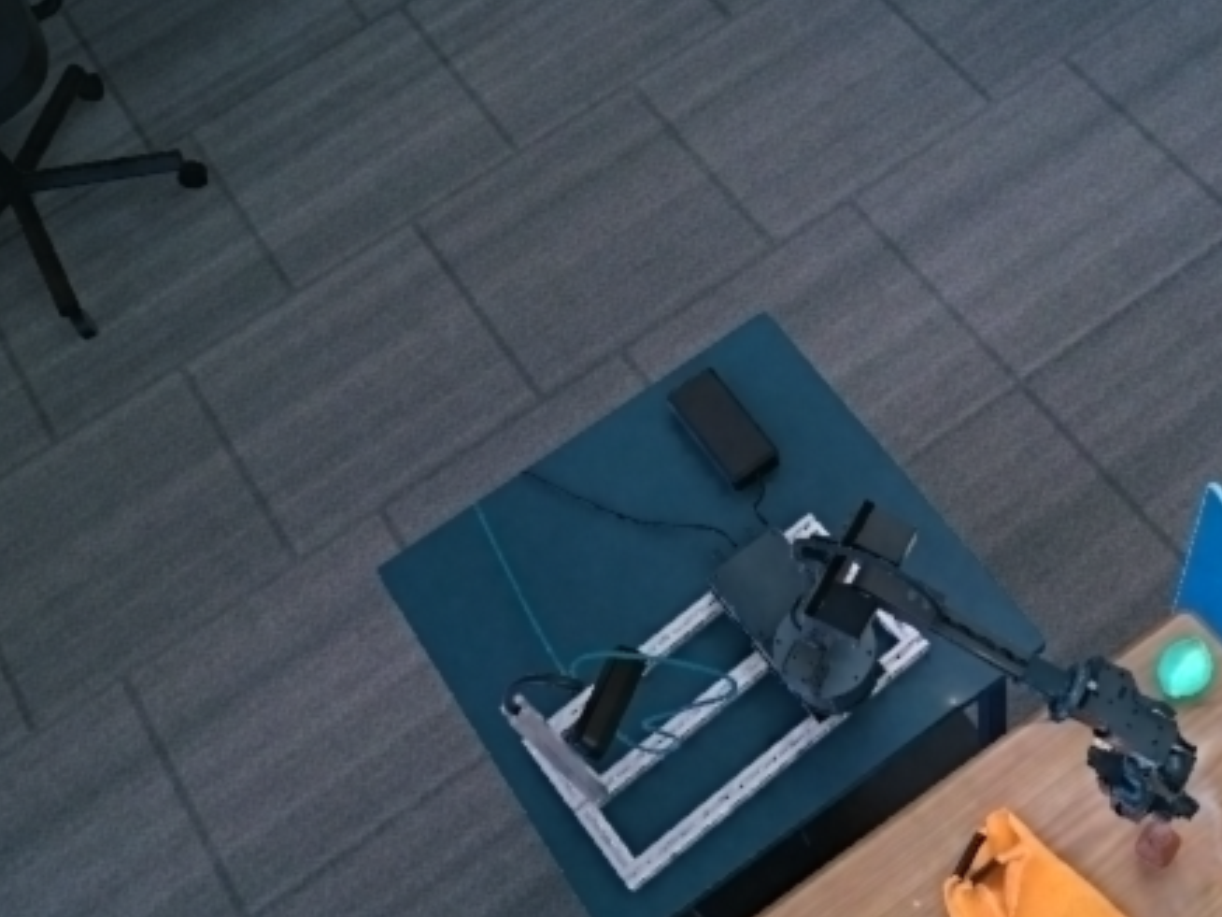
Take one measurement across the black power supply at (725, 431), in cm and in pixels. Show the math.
Physical span: about 14.2 cm
Edges: (685, 381), (761, 476)
Span in pixels = sqrt((761 - 685)^2 + (476 - 381)^2) = 122 px
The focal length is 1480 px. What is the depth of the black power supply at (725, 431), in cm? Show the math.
Distance = focal length * physical span / span in pixels = 1480 * 14.2 / 122 = 172.3 cm
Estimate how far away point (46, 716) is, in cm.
246.1
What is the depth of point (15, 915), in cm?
232.1
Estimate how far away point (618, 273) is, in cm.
270.0
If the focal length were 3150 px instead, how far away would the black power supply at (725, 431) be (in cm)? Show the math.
Distance = focal length * physical span / span in pixels = 3150 * 14.2 / 122 = 366.6 cm
